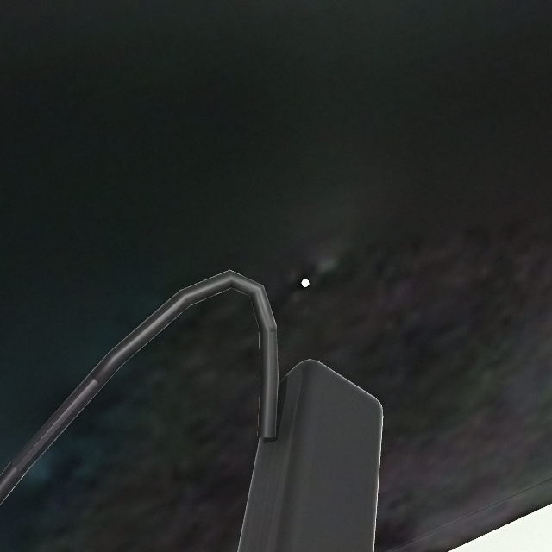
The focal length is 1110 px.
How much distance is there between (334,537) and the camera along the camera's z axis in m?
0.33

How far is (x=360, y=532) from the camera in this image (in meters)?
0.33

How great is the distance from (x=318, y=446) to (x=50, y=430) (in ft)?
0.28

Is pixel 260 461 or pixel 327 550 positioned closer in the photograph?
pixel 327 550

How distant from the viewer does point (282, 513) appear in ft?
1.06

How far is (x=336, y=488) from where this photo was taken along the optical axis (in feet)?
1.12

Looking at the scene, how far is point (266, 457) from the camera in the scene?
361 mm

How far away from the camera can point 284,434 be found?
14.12 inches

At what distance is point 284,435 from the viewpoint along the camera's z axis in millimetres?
358

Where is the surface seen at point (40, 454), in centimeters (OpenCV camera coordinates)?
(-7.4, 5.6, 34.9)

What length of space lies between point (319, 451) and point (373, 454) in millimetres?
24

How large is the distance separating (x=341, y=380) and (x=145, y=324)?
0.07 meters

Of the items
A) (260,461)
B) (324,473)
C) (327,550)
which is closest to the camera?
(327,550)

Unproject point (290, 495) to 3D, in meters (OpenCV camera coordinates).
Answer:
(0.004, 0.065, 0.329)

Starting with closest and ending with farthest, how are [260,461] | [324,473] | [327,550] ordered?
[327,550]
[324,473]
[260,461]

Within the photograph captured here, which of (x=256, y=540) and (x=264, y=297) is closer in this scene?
(x=256, y=540)

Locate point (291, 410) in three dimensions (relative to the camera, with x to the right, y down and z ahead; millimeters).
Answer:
(5, 44, 364)

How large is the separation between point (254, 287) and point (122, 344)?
0.150 feet

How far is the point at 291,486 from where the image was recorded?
1.089 ft

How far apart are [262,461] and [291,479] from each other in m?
0.03

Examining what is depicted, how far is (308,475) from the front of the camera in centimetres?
33.6

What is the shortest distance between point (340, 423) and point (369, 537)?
0.04 m
